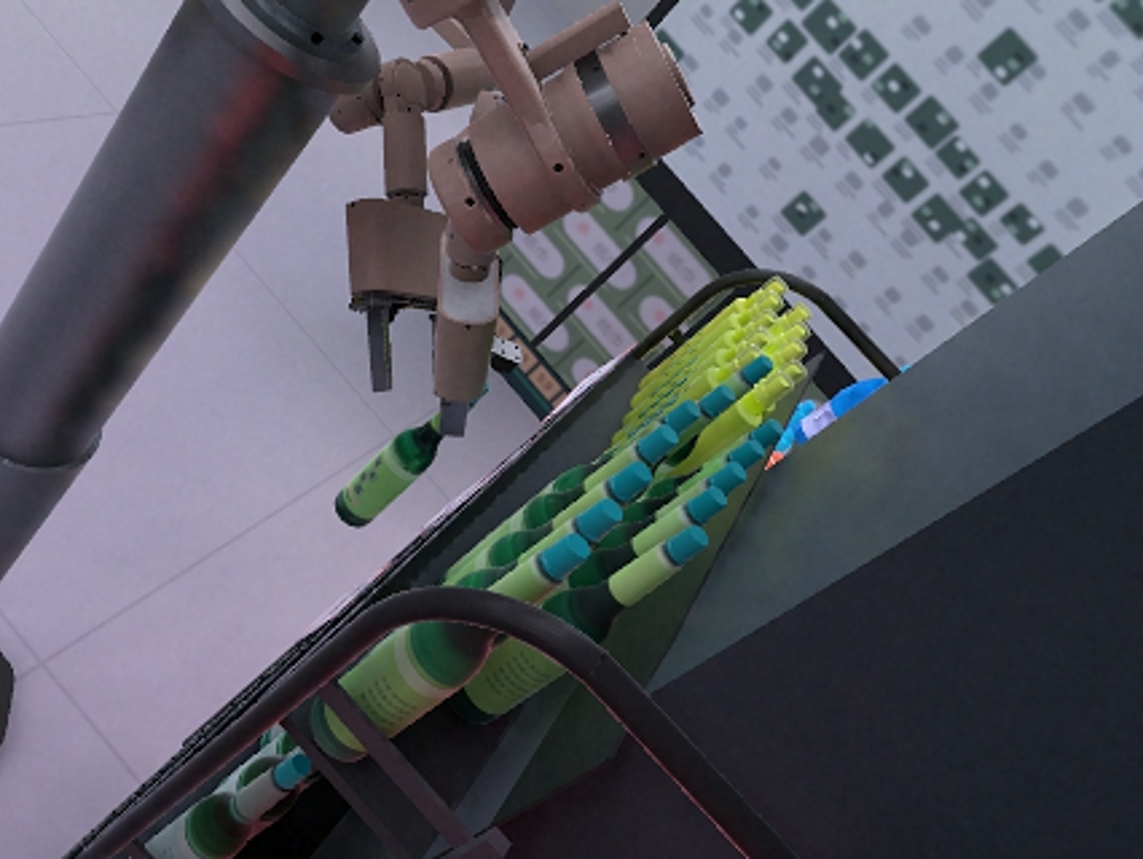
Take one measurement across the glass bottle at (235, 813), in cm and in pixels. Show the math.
Physical size ≈ 4.0 cm
Endpoints: (218, 791), (251, 833)
Size in pixels = √((251 - 218)² + (833 - 791)²) = 53 px
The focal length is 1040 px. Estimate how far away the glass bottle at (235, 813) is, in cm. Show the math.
Depth = focal length · physical size / size in pixels = 1040 · 4.0 / 53 = 78.5 cm
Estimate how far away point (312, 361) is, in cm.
293.7
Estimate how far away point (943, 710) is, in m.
0.539
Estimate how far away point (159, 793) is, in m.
0.740
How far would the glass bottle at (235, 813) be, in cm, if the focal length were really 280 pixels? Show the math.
Depth = focal length · physical size / size in pixels = 280 · 4.0 / 53 = 21.1 cm
